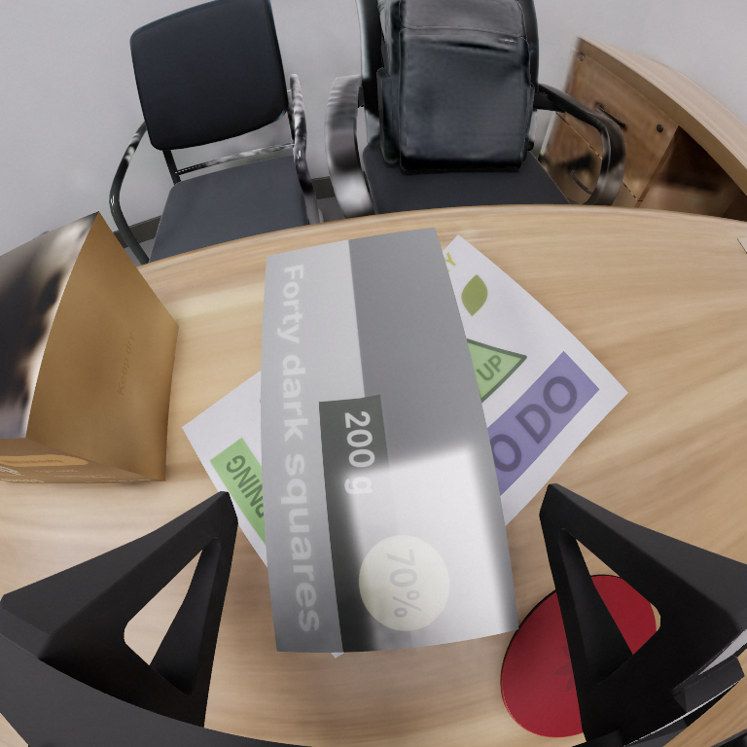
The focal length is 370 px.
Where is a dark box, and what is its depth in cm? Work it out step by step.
Pixel: (357, 491)
Endpoints: (261, 457), (487, 429)
Span in pixels = sqrt((487 - 261)**2 + (457 - 429)**2) = 228 px
Actual span ~ 6.3 cm
Depth = focal length * actual span / span in pixels = 370 * 6.3 / 228 = 10.2 cm
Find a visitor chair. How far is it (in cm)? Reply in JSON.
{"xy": [186, 82], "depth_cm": 66.8}
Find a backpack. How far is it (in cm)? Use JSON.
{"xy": [452, 82], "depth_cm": 59.8}
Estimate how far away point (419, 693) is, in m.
0.124
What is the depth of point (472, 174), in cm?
77.1
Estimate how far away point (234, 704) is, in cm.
12.0
